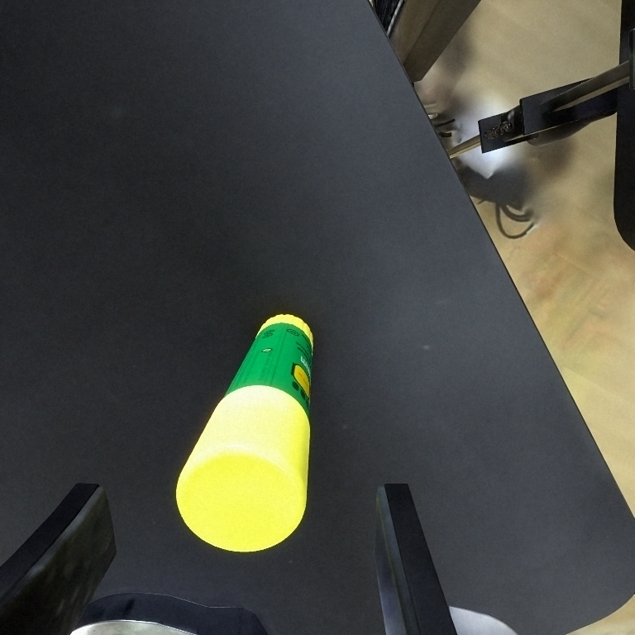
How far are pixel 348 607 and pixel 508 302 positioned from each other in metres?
0.233

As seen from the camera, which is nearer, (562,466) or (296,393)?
(296,393)

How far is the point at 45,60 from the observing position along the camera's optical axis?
0.154m

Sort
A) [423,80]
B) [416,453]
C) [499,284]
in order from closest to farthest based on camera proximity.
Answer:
[499,284]
[416,453]
[423,80]

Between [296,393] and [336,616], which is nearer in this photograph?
[296,393]

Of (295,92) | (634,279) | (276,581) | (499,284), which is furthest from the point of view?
(634,279)

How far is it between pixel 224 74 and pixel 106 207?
85 mm

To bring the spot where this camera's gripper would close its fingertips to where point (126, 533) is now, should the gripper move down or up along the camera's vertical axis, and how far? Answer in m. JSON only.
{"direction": "down", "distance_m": 0.094}

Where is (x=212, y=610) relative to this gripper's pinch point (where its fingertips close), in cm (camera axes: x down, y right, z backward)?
(15.6, -5.5, -15.0)

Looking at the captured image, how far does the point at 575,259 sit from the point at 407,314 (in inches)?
38.05

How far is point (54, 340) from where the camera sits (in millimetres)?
190

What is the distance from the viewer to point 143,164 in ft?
0.544

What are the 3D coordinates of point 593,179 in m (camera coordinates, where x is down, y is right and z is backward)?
(-0.340, 0.681, -0.852)

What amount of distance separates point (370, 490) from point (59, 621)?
17.8 cm

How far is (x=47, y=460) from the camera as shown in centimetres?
21.0

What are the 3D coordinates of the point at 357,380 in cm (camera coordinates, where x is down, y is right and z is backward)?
(3.6, 2.3, -19.6)

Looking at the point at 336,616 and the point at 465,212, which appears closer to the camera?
the point at 465,212

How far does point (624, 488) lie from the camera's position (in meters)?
1.095

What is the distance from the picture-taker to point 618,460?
1.068 meters

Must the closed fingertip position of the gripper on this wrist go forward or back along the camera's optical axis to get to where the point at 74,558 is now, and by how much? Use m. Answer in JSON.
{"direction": "back", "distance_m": 0.020}

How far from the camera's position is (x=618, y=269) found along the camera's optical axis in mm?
911

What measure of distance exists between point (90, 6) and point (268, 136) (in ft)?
0.297

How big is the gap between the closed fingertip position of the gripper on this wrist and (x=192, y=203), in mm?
138

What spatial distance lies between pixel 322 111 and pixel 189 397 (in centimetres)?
16.5

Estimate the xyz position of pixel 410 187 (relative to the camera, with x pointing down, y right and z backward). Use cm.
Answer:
(-6.3, 4.5, -16.8)

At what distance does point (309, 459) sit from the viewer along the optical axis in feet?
0.688

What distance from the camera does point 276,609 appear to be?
9.56 inches
